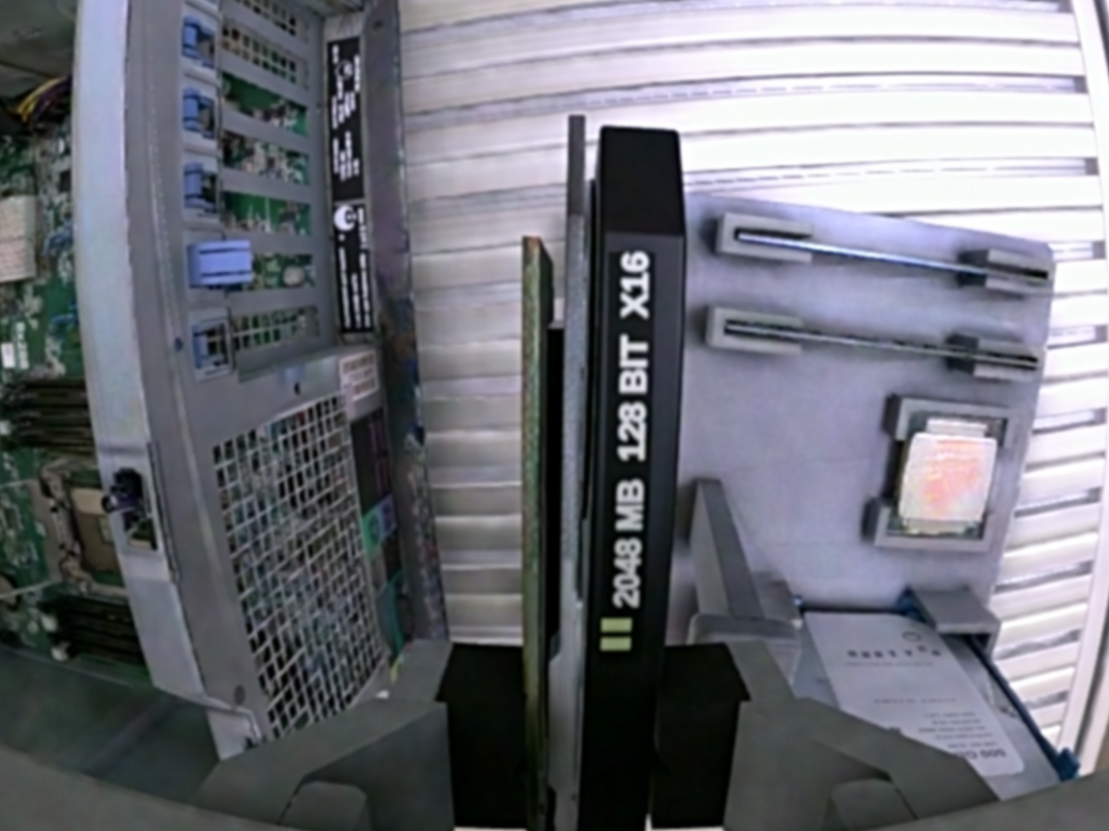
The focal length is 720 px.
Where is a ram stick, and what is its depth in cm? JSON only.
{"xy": [912, 344], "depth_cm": 25.5}
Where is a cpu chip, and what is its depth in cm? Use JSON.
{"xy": [952, 483], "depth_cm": 26.7}
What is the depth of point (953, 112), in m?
0.273
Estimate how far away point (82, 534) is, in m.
0.317
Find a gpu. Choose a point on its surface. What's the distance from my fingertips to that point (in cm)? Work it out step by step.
Where the fingertips would meet: at (588, 688), depth ≈ 8.4 cm
Gpu: at (602, 629), depth ≈ 6.8 cm
Ahead = object depth − fingertip depth = 6.8 − 8.4 = -1.6 cm
Right of the fingertips ≈ 0.1 cm
Down from the fingertips ≈ -1.6 cm
Straight-line distance = √(ahead² + right² + down²) = √((-1.6)² + 0.1² + (-1.6)²) = 2.3 cm
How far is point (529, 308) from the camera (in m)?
0.066
